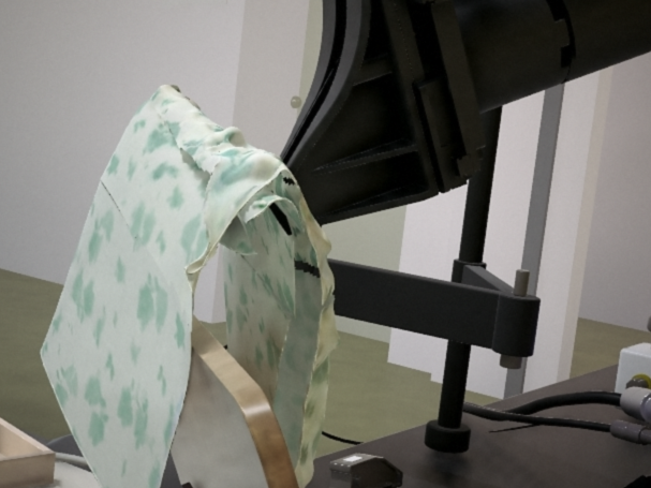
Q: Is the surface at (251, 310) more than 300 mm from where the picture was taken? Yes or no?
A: Yes.
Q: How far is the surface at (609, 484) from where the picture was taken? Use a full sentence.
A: From the lens, the surface at (609, 484) is about 1159 mm away.
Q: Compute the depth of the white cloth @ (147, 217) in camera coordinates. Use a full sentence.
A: The camera sees the white cloth @ (147, 217) at a depth of 528 mm.
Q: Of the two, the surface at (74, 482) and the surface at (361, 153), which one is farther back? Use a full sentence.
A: Ranking the surface at (74, 482) and the surface at (361, 153) by depth, the farther comes out as the surface at (74, 482).
